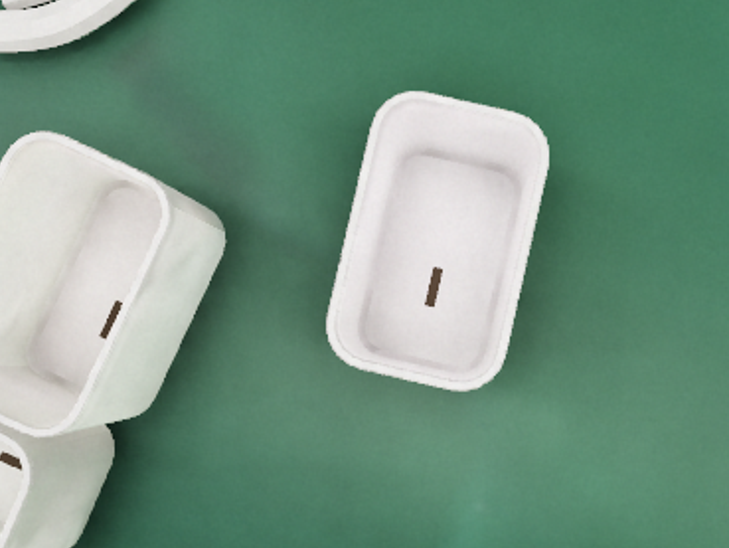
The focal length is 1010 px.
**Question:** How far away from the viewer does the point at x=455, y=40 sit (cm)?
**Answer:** Somewhere near 20.6 cm.

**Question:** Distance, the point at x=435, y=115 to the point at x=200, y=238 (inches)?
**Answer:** My estimate is 1.9 in.

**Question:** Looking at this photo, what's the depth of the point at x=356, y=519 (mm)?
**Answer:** It's 201 mm away.

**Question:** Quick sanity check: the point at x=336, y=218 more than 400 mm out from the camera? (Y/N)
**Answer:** N.

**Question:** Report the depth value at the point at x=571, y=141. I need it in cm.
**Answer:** Approximately 20.2 cm.

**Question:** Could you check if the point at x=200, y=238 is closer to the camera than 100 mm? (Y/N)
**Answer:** N.

